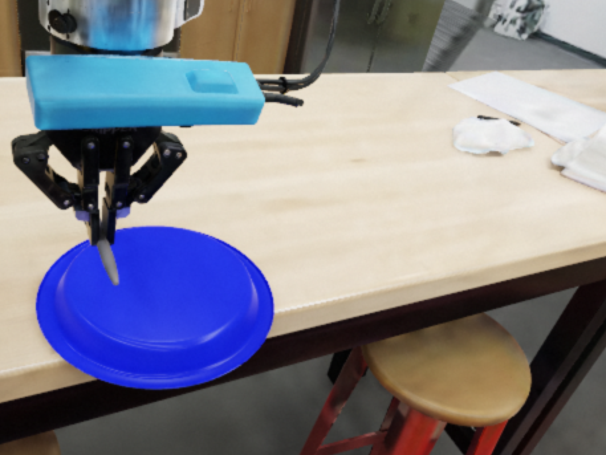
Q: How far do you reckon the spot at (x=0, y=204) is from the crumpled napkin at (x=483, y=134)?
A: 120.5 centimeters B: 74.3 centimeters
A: B: 74.3 centimeters
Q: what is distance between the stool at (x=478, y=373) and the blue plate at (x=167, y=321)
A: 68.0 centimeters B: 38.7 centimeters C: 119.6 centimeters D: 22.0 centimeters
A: A: 68.0 centimeters
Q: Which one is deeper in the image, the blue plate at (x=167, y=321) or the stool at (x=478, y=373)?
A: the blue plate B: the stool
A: B: the stool
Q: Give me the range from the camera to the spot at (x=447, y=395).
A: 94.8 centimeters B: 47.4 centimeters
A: A: 94.8 centimeters
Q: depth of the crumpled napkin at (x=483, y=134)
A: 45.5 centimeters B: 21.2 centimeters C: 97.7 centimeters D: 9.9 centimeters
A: C: 97.7 centimeters
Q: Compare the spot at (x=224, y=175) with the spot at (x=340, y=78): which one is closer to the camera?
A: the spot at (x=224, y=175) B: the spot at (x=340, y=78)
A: A: the spot at (x=224, y=175)
